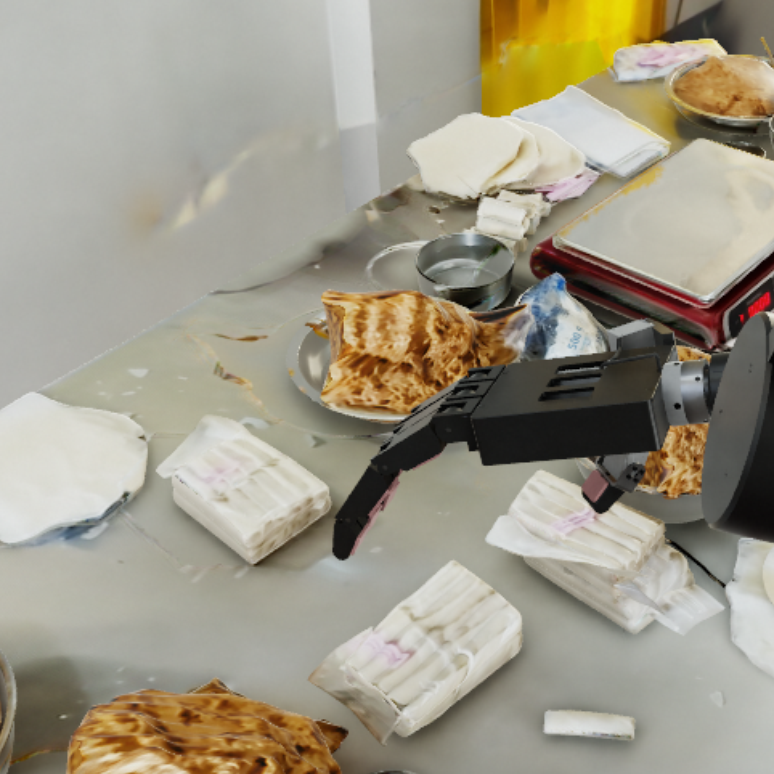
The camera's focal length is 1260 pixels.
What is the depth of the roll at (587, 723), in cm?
107.6
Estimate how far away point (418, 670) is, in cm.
109.0
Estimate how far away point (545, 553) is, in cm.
118.1
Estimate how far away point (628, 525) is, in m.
1.196
